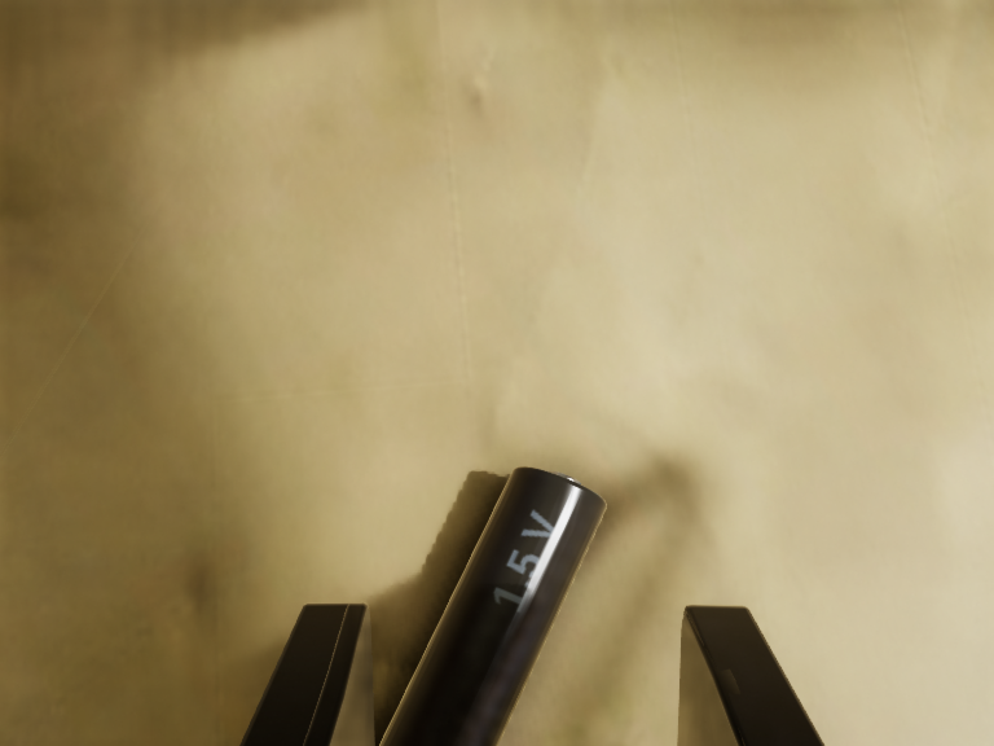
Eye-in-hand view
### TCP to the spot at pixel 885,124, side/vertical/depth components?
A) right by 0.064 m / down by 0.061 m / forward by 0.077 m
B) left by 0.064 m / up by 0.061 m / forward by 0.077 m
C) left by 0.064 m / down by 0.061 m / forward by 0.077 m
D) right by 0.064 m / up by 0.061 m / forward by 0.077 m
D

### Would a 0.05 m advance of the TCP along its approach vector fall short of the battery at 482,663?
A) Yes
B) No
B

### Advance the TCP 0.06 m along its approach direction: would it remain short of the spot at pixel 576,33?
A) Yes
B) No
A

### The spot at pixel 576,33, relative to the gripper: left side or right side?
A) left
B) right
B

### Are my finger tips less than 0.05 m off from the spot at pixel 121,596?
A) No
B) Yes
A

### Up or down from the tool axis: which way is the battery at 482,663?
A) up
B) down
B

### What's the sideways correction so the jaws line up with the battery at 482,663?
left by 0.005 m

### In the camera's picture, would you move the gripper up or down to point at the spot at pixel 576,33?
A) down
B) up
B

